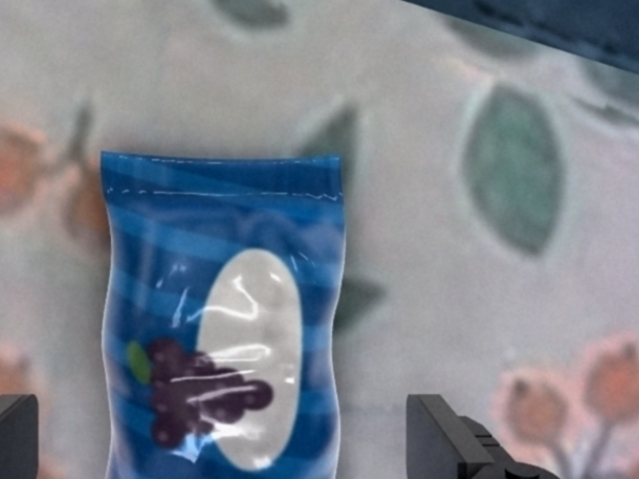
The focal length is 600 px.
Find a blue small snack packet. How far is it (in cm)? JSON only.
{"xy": [201, 363], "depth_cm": 12.8}
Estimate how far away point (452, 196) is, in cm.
16.2
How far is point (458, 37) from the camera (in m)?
0.16
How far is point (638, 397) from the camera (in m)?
0.16
